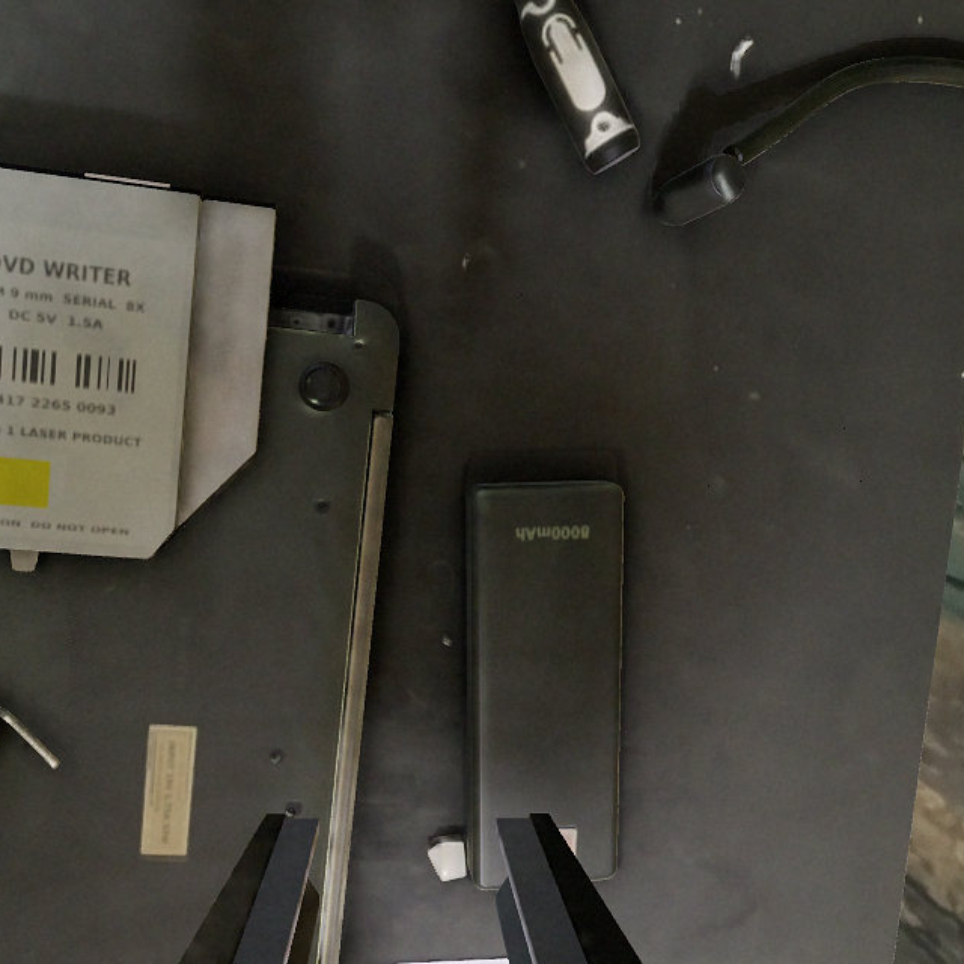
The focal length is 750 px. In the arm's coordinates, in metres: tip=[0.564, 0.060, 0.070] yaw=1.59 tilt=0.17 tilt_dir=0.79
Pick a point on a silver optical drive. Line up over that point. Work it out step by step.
Silver optical drive: at (107, 330)
Going straight down, the gripper lands at: (365, 661)
Offset right in the picture ≈ -0.087 m
Offset up in the picture ≈ 0.124 m
Picture right, in the arm's axes = (cos(yaw), sin(yaw)) = (cos(1.59), sin(1.59)) = (-0.019, 1.000)
Picture up, in the arm's axes = (-sin(yaw), cos(yaw)) = (-1.000, -0.019)
Move = offset right · picture right + offset up · picture up = -0.087 · (-0.019, 1.000) + 0.124 · (-1.000, -0.019) = (-0.122, -0.089) m
Goal = tip + move = (0.564, 0.060) + (-0.122, -0.089) = (0.442, -0.029) m
Distance to move = √((-0.122)² + (-0.089)²) = 0.151 m
Lined up already (within 0.02 m)? 0.151 ≥ 0.02, so no
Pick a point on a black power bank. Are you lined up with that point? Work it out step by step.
Black power bank: at (553, 574)
Going straight down, the gripper lands at: (365, 661)
Offset right in the picture ≈ 0.074 m
Offset up in the picture ≈ 0.033 m
Picture right, in the arm's axes = (cos(yaw), sin(yaw)) = (cos(1.59), sin(1.59)) = (-0.019, 1.000)
Picture up, in the arm's axes = (-sin(yaw), cos(yaw)) = (-1.000, -0.019)
Move = offset right · picture right + offset up · picture up = 0.074 · (-0.019, 1.000) + 0.033 · (-1.000, -0.019) = (-0.034, 0.073) m
Goal = tip + move = (0.564, 0.060) + (-0.034, 0.073) = (0.530, 0.133) m
Distance to move = √((-0.034)² + 0.073²) = 0.081 m
Lined up (within 0.02 m)? 0.081 ≥ 0.02, so no
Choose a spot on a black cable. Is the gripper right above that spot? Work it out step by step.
Black cable: at (701, 192)
Going straight down, the gripper lands at: (365, 661)
Offset right in the picture ≈ 0.119 m
Offset up in the picture ≈ 0.174 m
Picture right, in the arm's axes = (cos(yaw), sin(yaw)) = (cos(1.59), sin(1.59)) = (-0.019, 1.000)
Picture up, in the arm's axes = (-sin(yaw), cos(yaw)) = (-1.000, -0.019)
Move = offset right · picture right + offset up · picture up = 0.119 · (-0.019, 1.000) + 0.174 · (-1.000, -0.019) = (-0.176, 0.116) m
Goal = tip + move = (0.564, 0.060) + (-0.176, 0.116) = (0.388, 0.176) m
Distance to move = √((-0.176)² + 0.116²) = 0.211 m
Lined up (within 0.02 m)? 0.211 ≥ 0.02, so no
